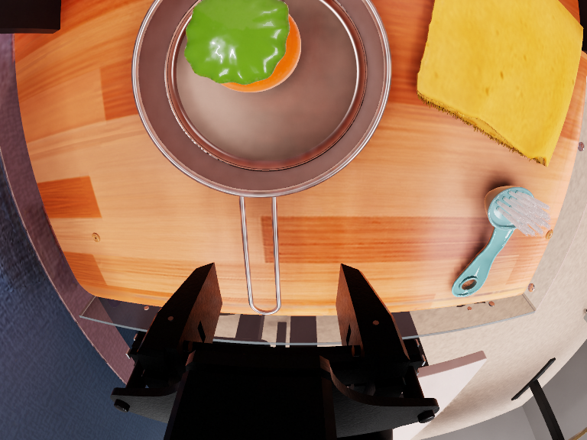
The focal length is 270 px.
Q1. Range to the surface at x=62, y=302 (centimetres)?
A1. 16

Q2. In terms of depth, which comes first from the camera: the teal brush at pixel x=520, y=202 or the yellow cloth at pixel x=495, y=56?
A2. yellow cloth

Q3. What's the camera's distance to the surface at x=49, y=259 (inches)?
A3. 6

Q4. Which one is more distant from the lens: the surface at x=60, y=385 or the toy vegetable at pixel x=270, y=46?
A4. surface at x=60, y=385

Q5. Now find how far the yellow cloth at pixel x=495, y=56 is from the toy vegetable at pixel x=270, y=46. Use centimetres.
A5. 12

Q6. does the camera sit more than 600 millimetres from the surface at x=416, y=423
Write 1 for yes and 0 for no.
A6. 0

